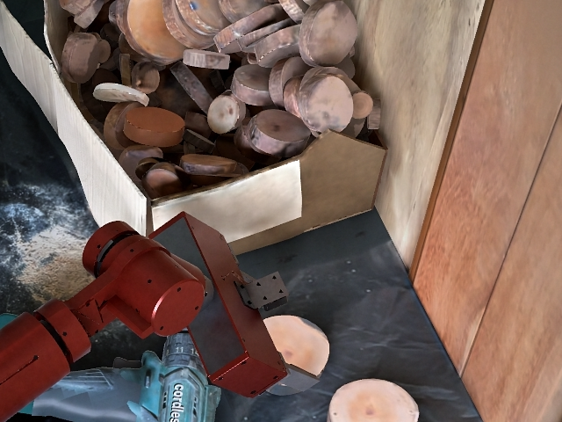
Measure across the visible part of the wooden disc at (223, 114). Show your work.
Physical span ≈ 4.5 cm
Edge pixels: (210, 128), (239, 99)
Apparent span = √((239 − 210)² + (128 − 99)²) = 41 px
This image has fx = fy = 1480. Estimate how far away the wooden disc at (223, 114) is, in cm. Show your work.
Depth = focal length × physical span ÷ apparent span = 1480 × 4.5 ÷ 41 = 162.4 cm
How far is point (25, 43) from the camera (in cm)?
154.9
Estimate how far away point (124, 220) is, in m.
1.492
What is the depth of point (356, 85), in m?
1.505
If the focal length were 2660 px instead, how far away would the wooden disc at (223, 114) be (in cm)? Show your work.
Depth = focal length × physical span ÷ apparent span = 2660 × 4.5 ÷ 41 = 292.0 cm
